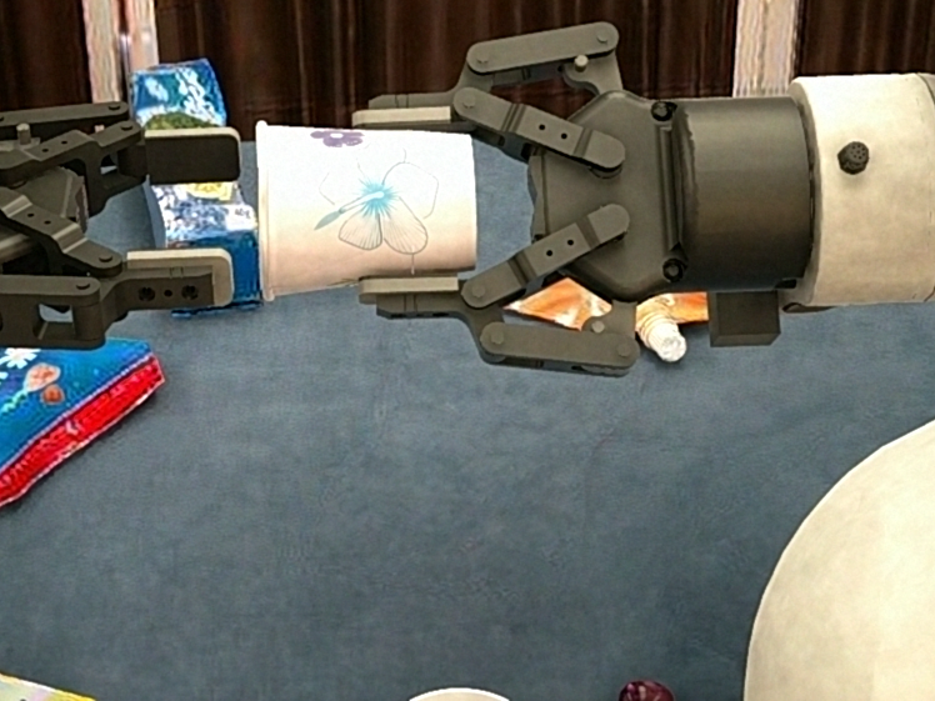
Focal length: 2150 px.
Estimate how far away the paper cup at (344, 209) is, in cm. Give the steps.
Real size ≈ 8.1 cm
Opposite edges: (259, 211), (476, 206)
Apparent size = √((476 - 259)² + (211 - 206)²) = 217 px
Depth = focal length × real size / apparent size = 2150 × 8.1 / 217 = 80.3 cm
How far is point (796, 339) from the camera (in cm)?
112.6
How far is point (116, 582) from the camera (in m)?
0.97
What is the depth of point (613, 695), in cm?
90.3
